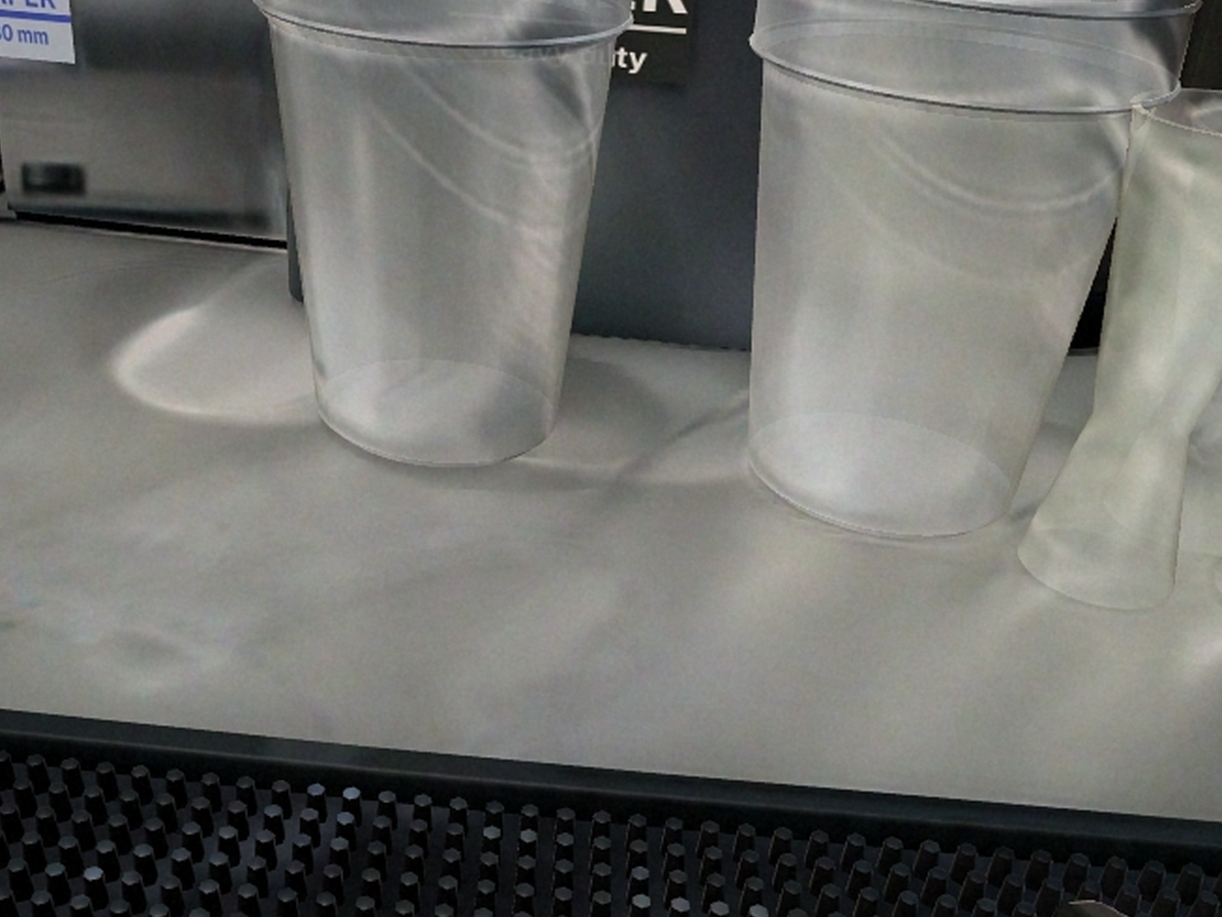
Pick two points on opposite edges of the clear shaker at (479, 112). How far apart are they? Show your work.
Actual span ~ 7.9 cm
Endpoints: (279, 112), (604, 112)
Span in the image = 604 - 279 = 325 px
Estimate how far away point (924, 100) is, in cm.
28.6
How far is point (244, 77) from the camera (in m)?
0.48
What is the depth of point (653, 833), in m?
0.25
